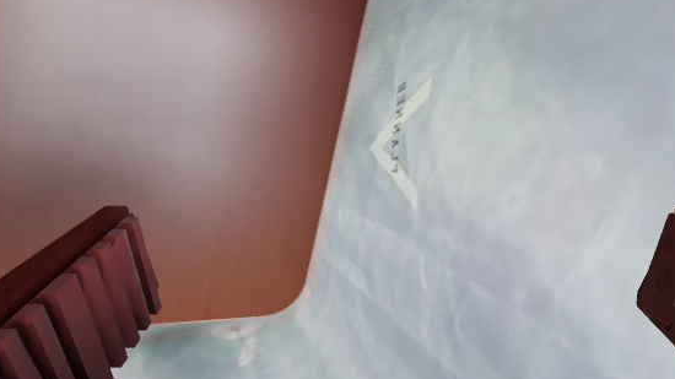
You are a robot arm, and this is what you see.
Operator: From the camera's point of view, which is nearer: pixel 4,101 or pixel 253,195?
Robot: pixel 4,101
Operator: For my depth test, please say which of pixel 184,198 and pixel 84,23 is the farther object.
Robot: pixel 184,198
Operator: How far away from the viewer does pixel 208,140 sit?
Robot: 14.8 inches
